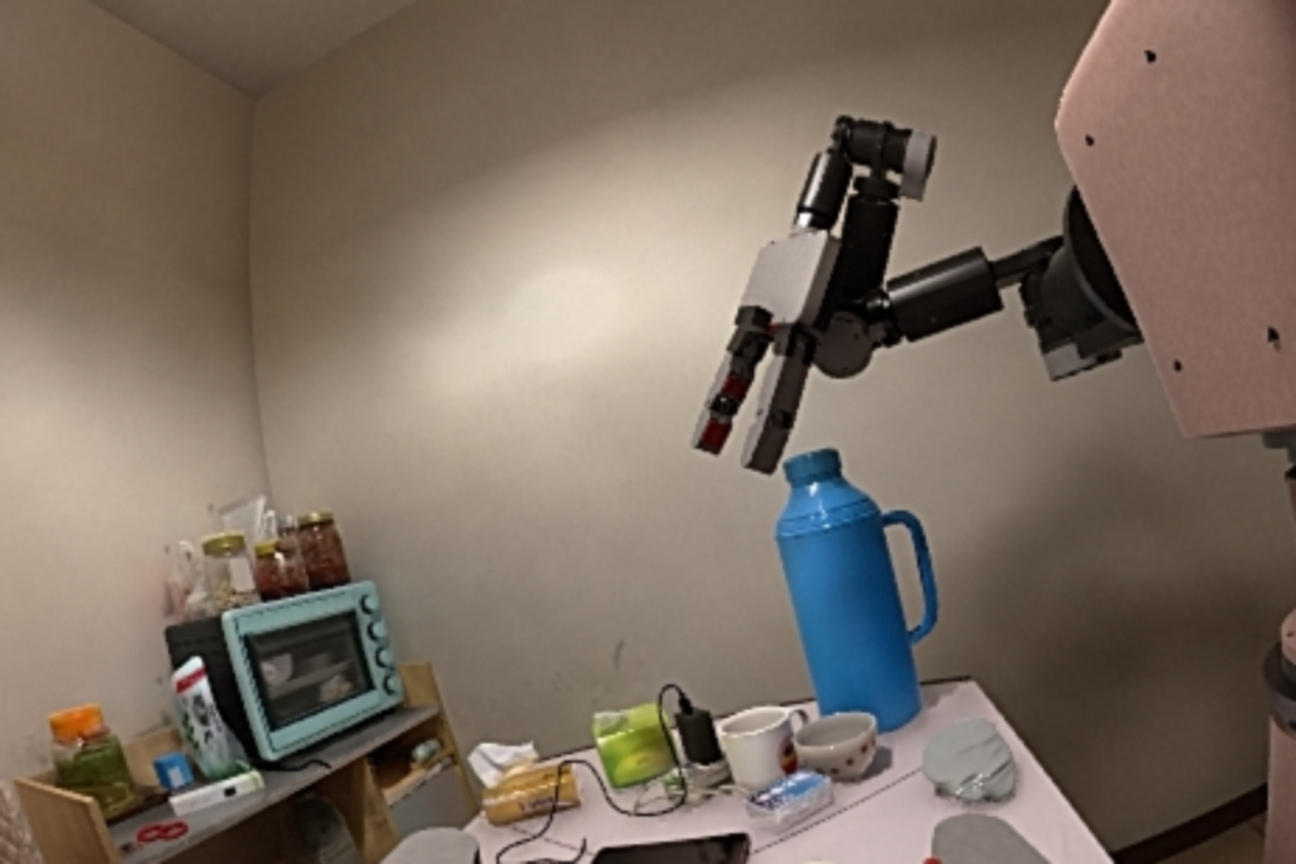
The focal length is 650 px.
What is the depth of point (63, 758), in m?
0.594
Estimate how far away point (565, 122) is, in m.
1.338
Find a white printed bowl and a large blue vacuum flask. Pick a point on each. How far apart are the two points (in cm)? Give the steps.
White printed bowl: at (845, 747), depth: about 64.5 cm
Large blue vacuum flask: at (854, 677), depth: about 76.9 cm
Gap in the image plane: about 5.1 cm
Depth gap = 76.9 - 64.5 = 12.4 cm
Straight-line distance = sqrt(gap in the image plane^2 + depth gap^2) = sqrt(5.1^2 + 12.4^2) = 13.4 cm
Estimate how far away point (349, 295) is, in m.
1.427
